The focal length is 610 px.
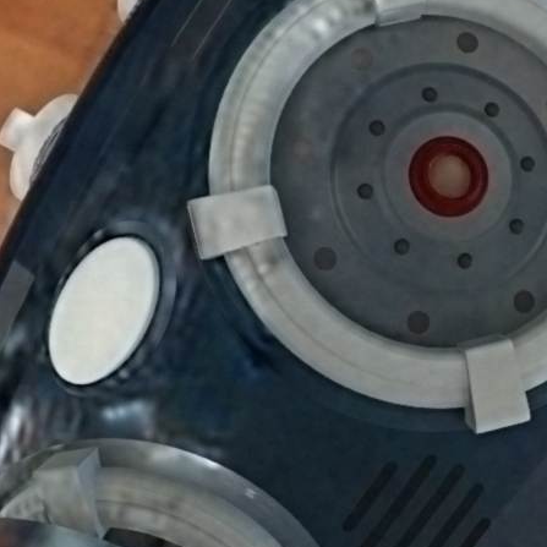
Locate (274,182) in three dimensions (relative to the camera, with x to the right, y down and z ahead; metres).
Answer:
(0.000, -0.016, 0.106)

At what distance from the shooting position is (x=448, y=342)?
0.340ft

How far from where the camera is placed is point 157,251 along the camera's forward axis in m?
0.109

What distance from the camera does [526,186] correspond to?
0.100 meters

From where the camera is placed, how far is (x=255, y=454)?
110 millimetres

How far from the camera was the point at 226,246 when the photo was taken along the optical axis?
0.098 metres

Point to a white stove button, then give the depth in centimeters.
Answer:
(87, 348), 10.8 centimeters

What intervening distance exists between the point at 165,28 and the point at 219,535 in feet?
0.306

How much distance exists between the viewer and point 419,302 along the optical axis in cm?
10.4

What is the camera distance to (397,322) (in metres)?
0.105

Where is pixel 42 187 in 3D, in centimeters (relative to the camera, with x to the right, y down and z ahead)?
(-4.3, -1.7, 11.0)

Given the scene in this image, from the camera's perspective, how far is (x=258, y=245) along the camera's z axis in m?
0.100
